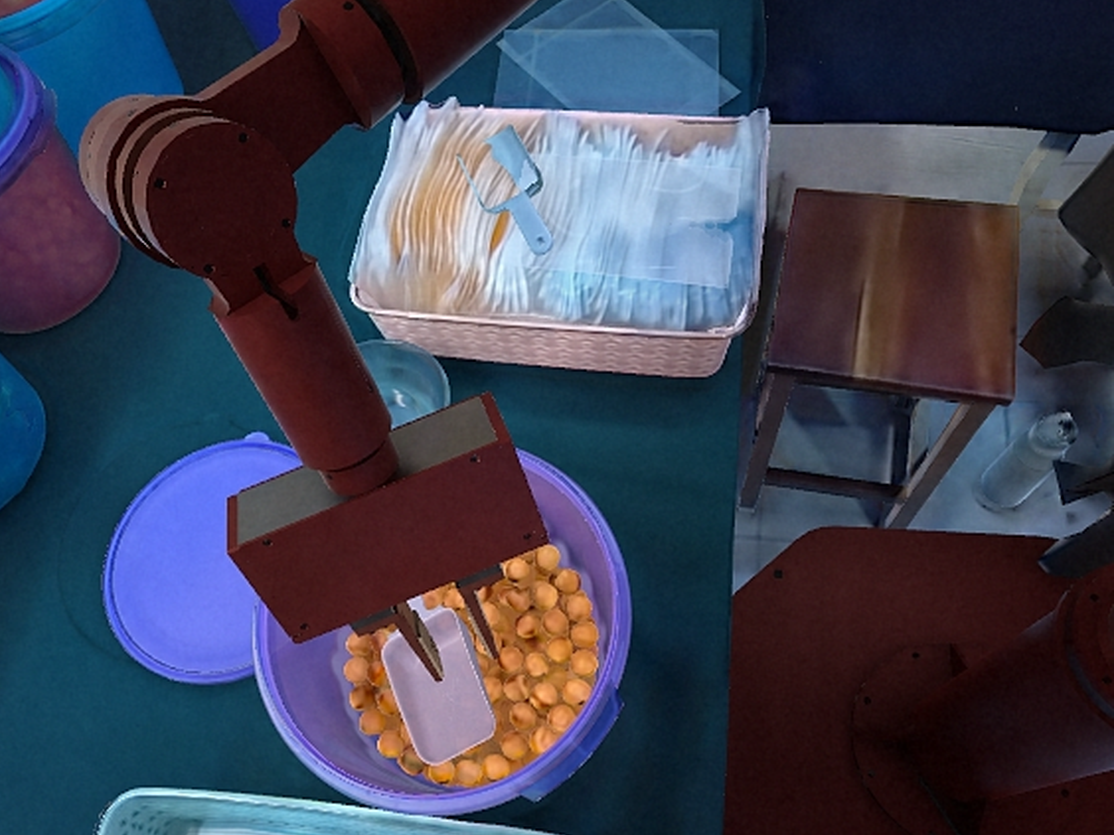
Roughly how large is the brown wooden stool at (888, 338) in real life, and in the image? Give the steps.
Real size ≈ 44.2 cm
Edges: (870, 499), (905, 195)
Apparent size = sqrt((905 - 870)^2 + (499 - 195)^2) = 306 px
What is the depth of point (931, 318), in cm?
105.6
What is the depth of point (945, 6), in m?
1.027
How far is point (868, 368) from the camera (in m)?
1.041
